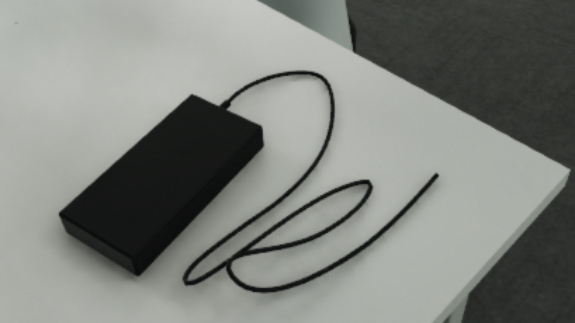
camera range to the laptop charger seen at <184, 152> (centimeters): 68.4
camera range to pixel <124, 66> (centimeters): 82.1
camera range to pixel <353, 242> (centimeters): 64.3
